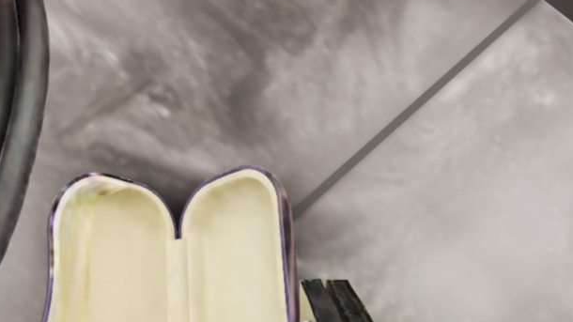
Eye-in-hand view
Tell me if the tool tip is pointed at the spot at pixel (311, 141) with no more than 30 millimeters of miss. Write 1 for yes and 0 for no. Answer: 0
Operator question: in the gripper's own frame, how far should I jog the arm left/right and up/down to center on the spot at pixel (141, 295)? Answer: Left: 69 millimeters, down: 28 millimeters.
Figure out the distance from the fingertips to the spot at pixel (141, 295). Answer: Around 105 millimeters.
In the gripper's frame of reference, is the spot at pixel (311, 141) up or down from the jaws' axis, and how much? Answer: Up: 37 millimeters.
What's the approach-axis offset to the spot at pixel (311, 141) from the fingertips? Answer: Around 121 millimeters.
